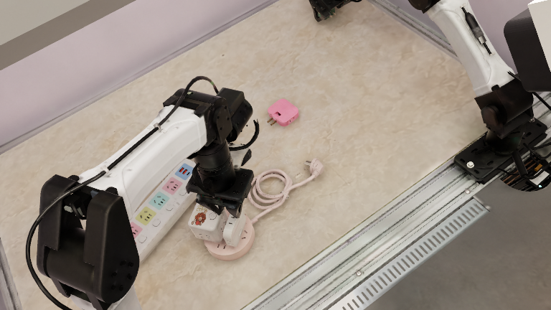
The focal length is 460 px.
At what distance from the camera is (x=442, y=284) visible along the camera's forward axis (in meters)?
0.82

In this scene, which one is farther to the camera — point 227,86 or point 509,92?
point 227,86

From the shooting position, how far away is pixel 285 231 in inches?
36.52

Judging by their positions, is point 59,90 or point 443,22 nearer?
point 443,22

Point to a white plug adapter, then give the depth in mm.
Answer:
(232, 223), 856 mm

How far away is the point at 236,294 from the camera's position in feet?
2.85

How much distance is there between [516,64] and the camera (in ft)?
0.81

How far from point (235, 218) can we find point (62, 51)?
2.119ft

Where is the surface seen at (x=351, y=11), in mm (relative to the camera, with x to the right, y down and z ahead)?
(211, -401, 1285)

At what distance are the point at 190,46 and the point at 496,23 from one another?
31.48 inches

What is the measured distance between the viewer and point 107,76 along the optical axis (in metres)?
1.25

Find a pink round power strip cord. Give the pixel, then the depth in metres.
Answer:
[316, 166], 0.966 metres

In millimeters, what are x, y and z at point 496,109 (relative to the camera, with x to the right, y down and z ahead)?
(407, -84, 851)

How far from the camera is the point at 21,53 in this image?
90 mm

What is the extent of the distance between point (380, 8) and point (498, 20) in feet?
1.11

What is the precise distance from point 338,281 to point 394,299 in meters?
0.10

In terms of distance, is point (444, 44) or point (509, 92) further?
point (444, 44)

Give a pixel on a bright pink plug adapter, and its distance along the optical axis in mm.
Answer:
(280,116), 1080 mm

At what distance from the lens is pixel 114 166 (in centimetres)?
51.5

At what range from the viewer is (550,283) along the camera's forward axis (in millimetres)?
794
